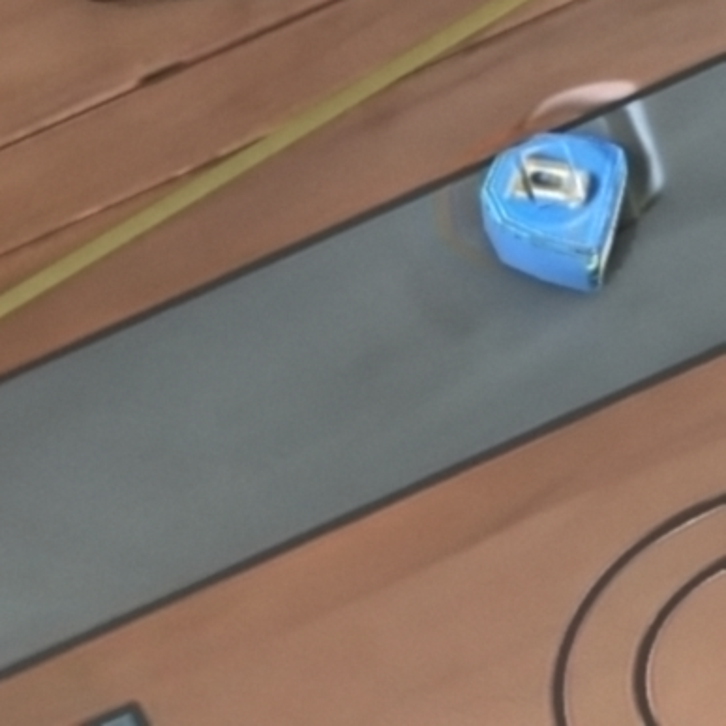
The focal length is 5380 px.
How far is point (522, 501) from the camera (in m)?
2.252
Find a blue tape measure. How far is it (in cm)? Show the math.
Pixel: (556, 207)
Edges: (531, 273), (569, 135)
Size in pixels = √((569 − 531)² + (273 − 135)²) = 143 px
Real size ≈ 6.3 cm
Depth = focal length × real size / size in pixels = 5380 × 6.3 / 143 = 237.0 cm
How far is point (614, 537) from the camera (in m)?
2.234
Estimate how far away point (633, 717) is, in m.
2.180
